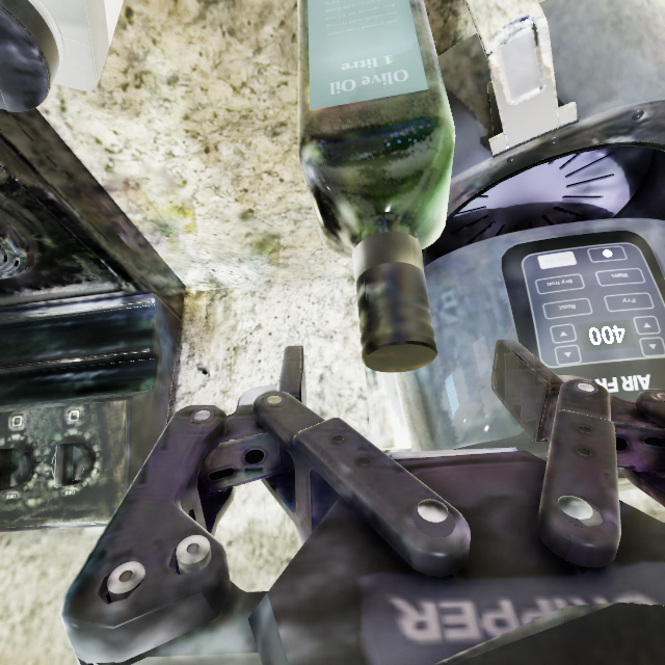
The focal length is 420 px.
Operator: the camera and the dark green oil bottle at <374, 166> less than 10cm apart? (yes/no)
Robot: no
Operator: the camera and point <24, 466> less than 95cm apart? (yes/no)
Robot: yes
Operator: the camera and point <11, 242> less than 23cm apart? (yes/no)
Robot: no
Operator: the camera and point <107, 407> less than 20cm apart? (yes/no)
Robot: no
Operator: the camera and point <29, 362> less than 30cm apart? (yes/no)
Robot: no
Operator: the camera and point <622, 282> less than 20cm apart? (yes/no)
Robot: no
